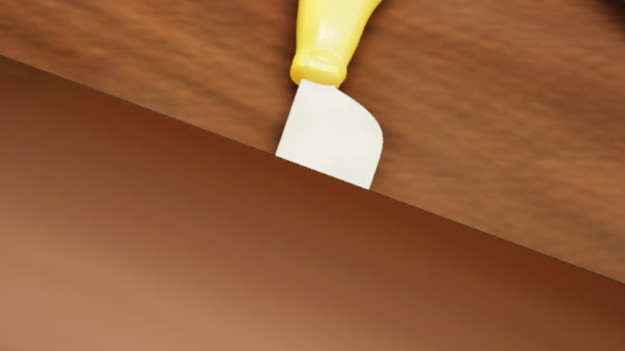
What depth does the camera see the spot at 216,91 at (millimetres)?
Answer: 532 millimetres
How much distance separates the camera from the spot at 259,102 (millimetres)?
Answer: 531 millimetres
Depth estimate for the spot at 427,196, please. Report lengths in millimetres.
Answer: 516 millimetres
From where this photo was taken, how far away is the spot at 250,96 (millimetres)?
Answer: 532 millimetres
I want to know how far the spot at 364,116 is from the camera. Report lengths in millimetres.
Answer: 522 millimetres
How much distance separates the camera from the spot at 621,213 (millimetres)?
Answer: 515 millimetres
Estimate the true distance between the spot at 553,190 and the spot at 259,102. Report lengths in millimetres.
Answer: 80 millimetres
